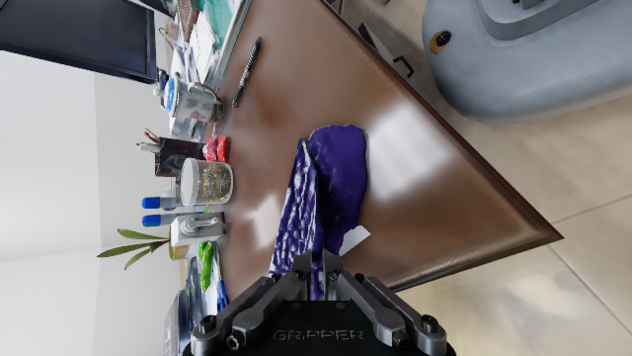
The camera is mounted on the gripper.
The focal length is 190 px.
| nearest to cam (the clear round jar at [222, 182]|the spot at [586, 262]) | clear round jar at [222, 182] |
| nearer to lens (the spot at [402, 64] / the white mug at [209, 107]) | white mug at [209, 107] |
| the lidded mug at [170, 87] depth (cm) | 40 |
